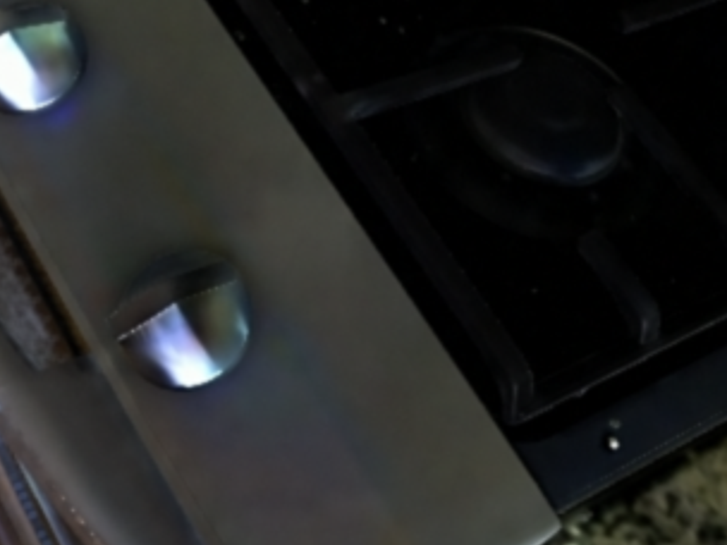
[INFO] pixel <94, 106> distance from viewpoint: 0.448 meters
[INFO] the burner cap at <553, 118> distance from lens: 0.527 meters
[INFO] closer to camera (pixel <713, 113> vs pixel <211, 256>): pixel <211, 256>
